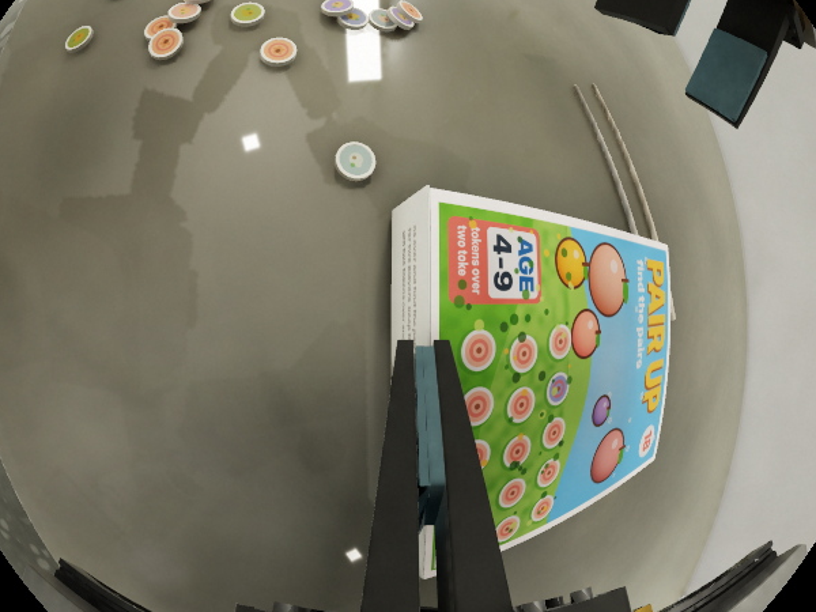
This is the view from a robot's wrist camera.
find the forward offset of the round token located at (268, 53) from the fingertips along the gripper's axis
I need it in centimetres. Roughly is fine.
Something like 9 cm.
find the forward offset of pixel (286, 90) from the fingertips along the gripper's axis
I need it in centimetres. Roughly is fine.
Something like 9 cm.
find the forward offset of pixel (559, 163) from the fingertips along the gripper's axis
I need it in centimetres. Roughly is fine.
Something like 13 cm.
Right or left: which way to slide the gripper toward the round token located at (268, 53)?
Left, I think.
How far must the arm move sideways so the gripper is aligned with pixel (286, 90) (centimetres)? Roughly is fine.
Roughly 6 cm left.
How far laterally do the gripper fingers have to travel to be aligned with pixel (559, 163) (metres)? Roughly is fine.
0.09 m right.
